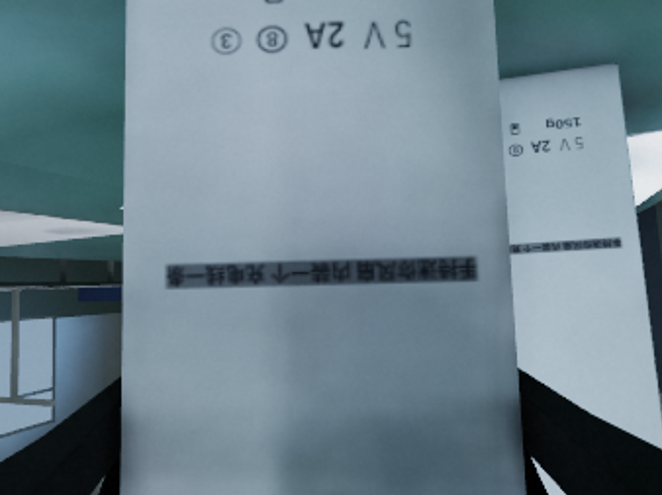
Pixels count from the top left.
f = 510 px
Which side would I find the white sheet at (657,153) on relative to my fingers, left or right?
Right
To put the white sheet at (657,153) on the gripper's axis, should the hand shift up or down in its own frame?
Down
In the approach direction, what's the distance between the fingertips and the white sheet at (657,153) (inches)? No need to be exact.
11 in
